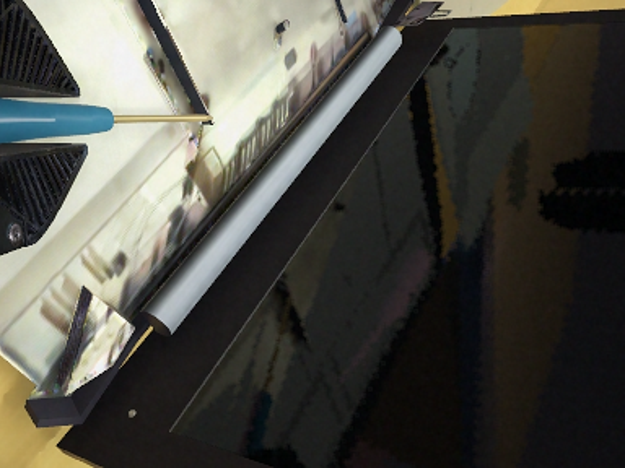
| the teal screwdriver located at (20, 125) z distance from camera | 0.183m |
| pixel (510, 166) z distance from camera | 0.274m |
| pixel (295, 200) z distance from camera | 0.302m |
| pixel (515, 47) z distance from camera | 0.355m |
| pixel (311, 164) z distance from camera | 0.323m |
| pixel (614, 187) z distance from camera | 0.245m |
